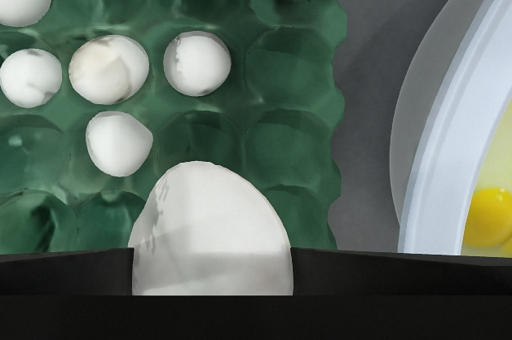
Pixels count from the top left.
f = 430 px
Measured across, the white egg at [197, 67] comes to 42 millimeters.
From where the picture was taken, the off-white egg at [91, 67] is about 242 millimeters away.
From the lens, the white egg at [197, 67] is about 248 millimeters away.
